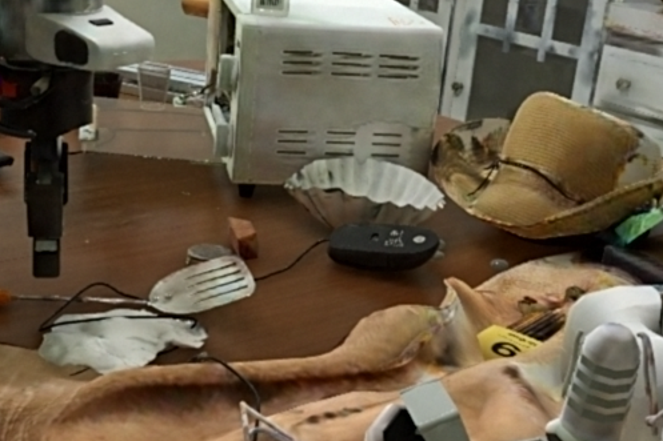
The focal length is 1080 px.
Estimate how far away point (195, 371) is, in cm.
73.0
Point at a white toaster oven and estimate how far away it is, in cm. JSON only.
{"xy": [258, 79], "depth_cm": 116.5}
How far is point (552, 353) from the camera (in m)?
0.83
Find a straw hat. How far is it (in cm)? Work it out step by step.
Pixel: (542, 183)
Edges: (544, 244), (605, 113)
Size in the image = sqrt((605 - 544)**2 + (244 - 113)**2) = 145 px
Physical size ~ 15.0 cm
Depth = focal length * physical size / size in the image = 1080 * 15.0 / 145 = 111.7 cm
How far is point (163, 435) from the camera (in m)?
0.71
